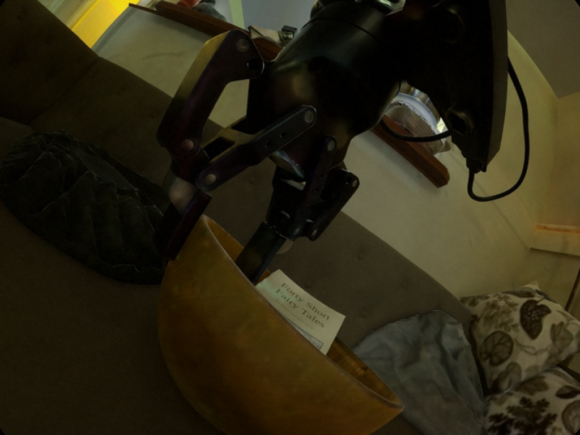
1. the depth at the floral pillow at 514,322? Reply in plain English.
Roughly 18.7 in from the viewpoint.
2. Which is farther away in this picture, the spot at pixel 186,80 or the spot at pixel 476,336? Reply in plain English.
The spot at pixel 476,336, it's more distant.
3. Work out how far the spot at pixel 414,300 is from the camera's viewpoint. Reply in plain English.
The depth is 23.4 in.
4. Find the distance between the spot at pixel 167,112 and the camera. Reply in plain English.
3.8 in from the camera.
